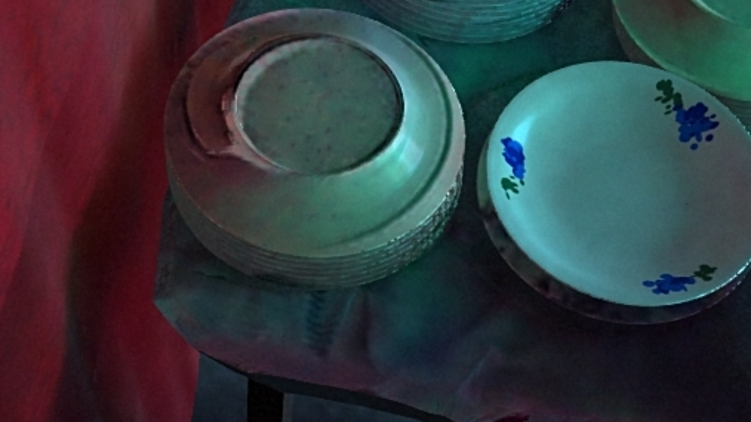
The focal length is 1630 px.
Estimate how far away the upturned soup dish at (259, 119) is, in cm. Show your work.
Physical size ≈ 24.2 cm
Edges: (162, 132), (464, 132)
Size in pixels = 464 − 162 = 302 px
Distance = focal length × physical size / size in pixels = 1630 × 24.2 / 302 = 130.6 cm
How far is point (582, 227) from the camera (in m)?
1.331
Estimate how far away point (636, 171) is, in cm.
137.0
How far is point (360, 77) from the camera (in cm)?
131.5
